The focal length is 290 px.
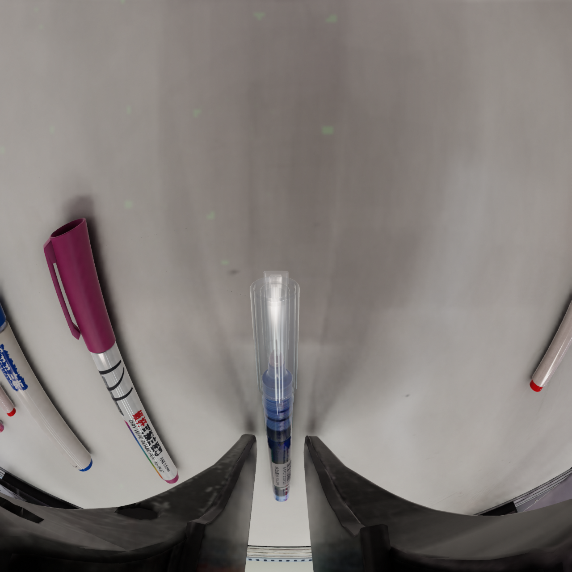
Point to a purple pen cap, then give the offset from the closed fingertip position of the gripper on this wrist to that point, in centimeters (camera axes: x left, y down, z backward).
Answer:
(74, 238), offset (5.5, -7.3, 4.2)

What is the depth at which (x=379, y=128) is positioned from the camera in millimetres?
61

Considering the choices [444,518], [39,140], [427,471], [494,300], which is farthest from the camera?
[427,471]

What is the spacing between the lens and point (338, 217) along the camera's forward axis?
0.07 metres

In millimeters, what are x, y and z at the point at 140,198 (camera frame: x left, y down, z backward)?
(39, -23, -69)

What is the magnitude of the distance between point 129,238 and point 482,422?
0.600 feet

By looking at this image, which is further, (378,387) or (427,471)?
(427,471)

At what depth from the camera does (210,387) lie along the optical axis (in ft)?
0.33

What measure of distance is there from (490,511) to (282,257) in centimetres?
47.9

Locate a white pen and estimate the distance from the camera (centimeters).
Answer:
(148,442), 10.6 centimeters

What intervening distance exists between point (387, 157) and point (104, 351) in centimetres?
10.1

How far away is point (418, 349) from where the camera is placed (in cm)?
9.3

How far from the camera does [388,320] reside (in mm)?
87

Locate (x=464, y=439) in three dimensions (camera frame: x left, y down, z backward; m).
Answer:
(-0.103, 0.088, -0.127)

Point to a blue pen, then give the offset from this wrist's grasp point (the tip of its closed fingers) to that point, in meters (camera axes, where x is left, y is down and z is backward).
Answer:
(282,437), offset (-0.001, -0.005, 0.010)

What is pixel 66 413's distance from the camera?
0.387ft

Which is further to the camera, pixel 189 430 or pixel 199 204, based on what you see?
pixel 189 430

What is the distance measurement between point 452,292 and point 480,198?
31 millimetres

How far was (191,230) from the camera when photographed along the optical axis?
2.89 inches

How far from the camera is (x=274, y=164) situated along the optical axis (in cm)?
6.6
